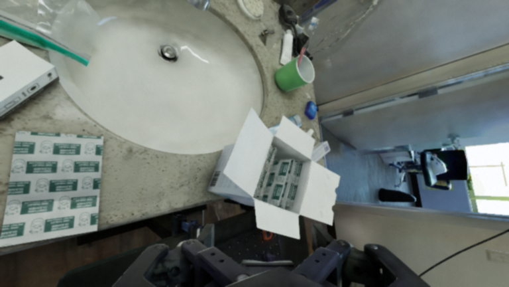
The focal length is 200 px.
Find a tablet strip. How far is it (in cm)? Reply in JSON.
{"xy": [57, 181], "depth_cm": 26.1}
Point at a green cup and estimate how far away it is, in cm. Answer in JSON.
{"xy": [305, 76], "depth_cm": 55.9}
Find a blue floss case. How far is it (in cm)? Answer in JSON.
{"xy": [311, 107], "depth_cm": 63.2}
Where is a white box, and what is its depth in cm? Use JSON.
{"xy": [240, 163], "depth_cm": 24.3}
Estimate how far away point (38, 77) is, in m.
0.235
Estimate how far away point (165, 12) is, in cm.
48.7
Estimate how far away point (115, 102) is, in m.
0.414
